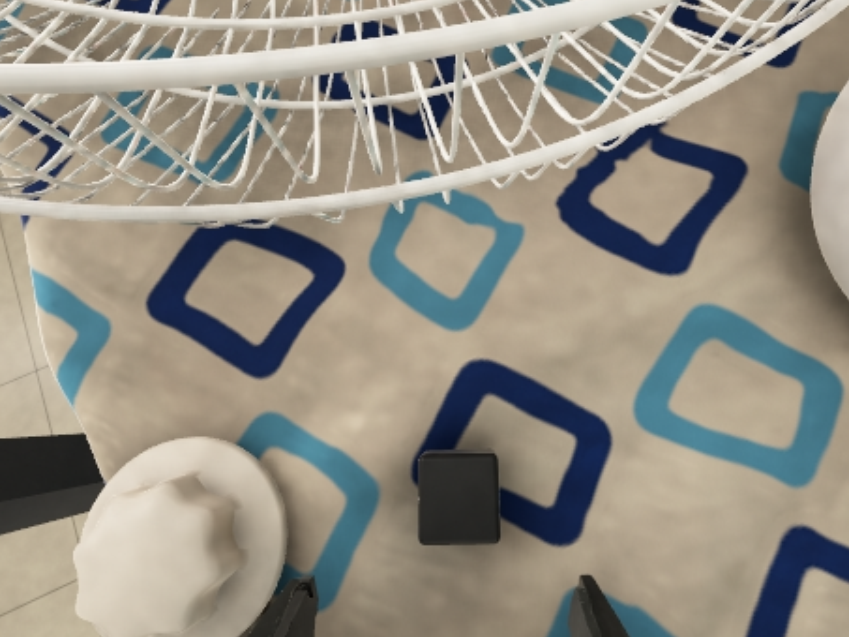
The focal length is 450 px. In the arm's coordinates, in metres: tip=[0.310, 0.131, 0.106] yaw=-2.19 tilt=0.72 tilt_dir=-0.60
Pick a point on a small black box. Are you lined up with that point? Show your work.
Small black box: pixel (446, 510)
Spot straight below the gripper: (449, 560)
Offset right in the picture ≈ 0.001 m
Offset up in the picture ≈ 0.018 m
Picture right, in the arm's axes = (cos(yaw), sin(yaw)) = (cos(-2.19), sin(-2.19)) = (-0.580, -0.814)
Picture up, in the arm's axes = (-sin(yaw), cos(yaw)) = (0.814, -0.580)
Move = offset right · picture right + offset up · picture up = 0.001 · (-0.580, -0.814) + 0.018 · (0.814, -0.580) = (0.014, -0.011) m
New position = tip + move = (0.310, 0.131) + (0.014, -0.011) = (0.324, 0.120) m
Length of the move = √(0.014² + (-0.011)²) = 0.018 m
Lined up (within 0.02 m)? 0.018 < 0.02, so yes
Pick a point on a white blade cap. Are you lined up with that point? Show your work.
White blade cap: pixel (207, 577)
Spot straight below the gripper: (449, 560)
Offset right in the picture ≈ -0.058 m
Offset up in the picture ≈ 0.002 m
Picture right, in the arm's axes = (cos(yaw), sin(yaw)) = (cos(-2.19), sin(-2.19)) = (-0.580, -0.814)
Picture up, in the arm's axes = (-sin(yaw), cos(yaw)) = (0.814, -0.580)
Move = offset right · picture right + offset up · picture up = -0.058 · (-0.580, -0.814) + 0.002 · (0.814, -0.580) = (0.035, 0.046) m
New position = tip + move = (0.310, 0.131) + (0.035, 0.046) = (0.345, 0.177) m
Length of the move = √(0.035² + 0.046²) = 0.058 m
Lined up (within 0.02 m)? 0.058 ≥ 0.02, so no
